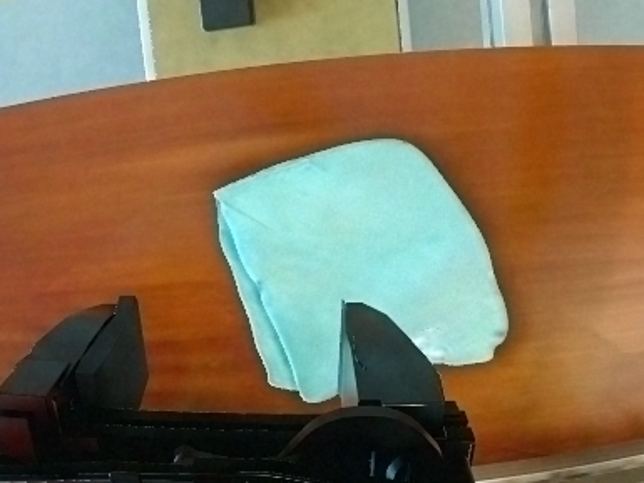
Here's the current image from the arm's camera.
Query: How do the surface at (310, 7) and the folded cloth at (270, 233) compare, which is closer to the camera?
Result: The folded cloth at (270, 233)
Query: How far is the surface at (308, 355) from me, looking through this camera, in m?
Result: 0.268m
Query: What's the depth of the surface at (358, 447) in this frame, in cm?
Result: 9.8cm
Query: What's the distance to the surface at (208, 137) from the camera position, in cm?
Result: 25.2cm
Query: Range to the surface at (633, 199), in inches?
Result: 10.1in
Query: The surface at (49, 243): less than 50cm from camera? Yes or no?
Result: Yes
